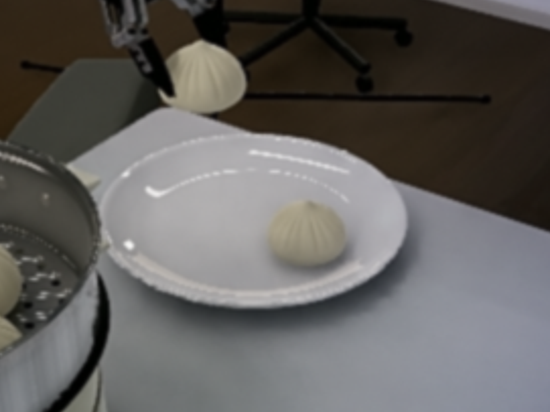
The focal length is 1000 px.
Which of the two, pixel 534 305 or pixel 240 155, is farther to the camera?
pixel 240 155

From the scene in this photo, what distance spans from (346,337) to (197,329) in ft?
0.43

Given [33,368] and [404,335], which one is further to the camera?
[404,335]

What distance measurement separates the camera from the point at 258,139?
1.14m

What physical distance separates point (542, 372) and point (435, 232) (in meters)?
0.22

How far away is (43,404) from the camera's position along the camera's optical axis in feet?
1.97

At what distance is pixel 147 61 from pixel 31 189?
17.0 cm

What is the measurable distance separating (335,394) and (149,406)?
0.508 ft

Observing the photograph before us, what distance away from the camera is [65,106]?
2.42 m

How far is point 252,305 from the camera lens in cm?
89.0

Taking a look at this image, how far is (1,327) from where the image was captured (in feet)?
2.02

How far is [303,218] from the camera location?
963mm

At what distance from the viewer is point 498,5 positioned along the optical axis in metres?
1.05

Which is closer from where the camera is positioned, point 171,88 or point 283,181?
point 171,88

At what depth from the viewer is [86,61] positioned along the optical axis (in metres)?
2.64

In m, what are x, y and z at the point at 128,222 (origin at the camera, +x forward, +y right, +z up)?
(1.019, -0.150, -0.017)

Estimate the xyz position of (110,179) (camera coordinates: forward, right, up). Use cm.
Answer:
(111.1, -18.3, 2.9)
